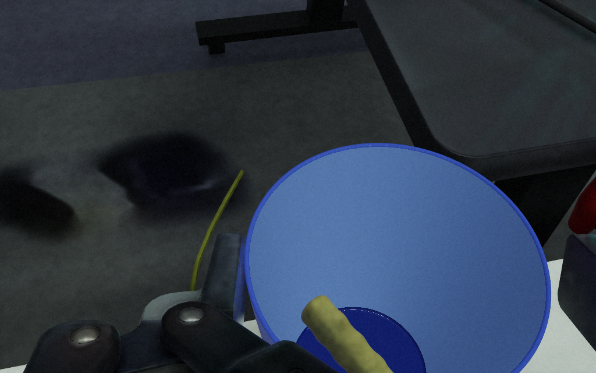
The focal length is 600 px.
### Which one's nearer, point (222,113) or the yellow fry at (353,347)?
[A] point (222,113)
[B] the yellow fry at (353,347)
B

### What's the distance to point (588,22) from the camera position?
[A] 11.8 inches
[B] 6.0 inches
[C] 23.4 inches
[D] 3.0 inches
A

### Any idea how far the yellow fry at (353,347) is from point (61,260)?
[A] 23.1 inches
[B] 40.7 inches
B

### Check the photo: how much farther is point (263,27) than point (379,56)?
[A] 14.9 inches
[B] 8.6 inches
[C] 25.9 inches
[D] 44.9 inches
D

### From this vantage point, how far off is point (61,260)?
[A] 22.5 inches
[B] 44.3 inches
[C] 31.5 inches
B

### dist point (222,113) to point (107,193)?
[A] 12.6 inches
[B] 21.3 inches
A

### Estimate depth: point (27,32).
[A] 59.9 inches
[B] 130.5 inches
A

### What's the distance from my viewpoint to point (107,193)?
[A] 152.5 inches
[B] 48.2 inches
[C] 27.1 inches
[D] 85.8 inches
B

